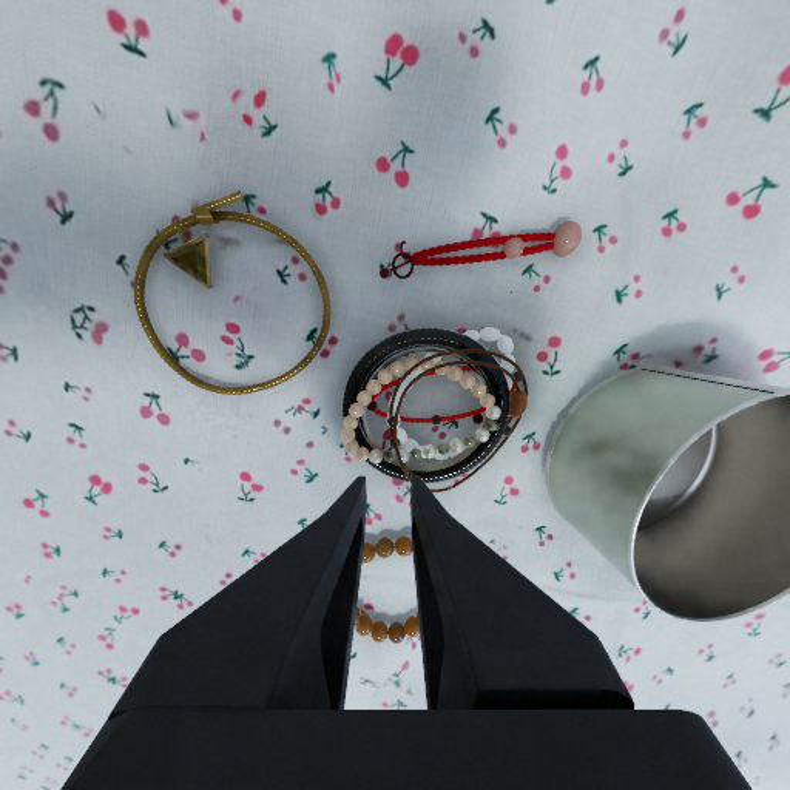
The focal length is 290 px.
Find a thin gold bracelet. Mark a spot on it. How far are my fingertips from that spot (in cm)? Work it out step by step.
Where the fingertips would meet: pixel (388, 489), depth: about 11.5 cm
Thin gold bracelet: pixel (205, 213), depth: about 10.6 cm
Forward = object depth - fingertip depth = 10.6 - 11.5 = -0.9 cm
Right of the fingertips: about -6.7 cm
Down from the fingertips: about -10.4 cm
Straight-line distance = sqrt(forward^2 + right^2 + down^2) = sqrt((-0.9)^2 + (-6.7)^2 + (-10.4)^2) = 12.4 cm
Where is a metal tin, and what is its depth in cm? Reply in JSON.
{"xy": [656, 477], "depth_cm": 9.8}
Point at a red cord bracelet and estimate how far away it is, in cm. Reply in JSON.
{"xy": [568, 239], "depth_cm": 11.7}
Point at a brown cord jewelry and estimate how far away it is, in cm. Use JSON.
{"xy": [516, 405], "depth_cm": 14.1}
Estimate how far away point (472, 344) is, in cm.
12.4
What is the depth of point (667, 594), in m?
0.130
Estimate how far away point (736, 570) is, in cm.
13.4
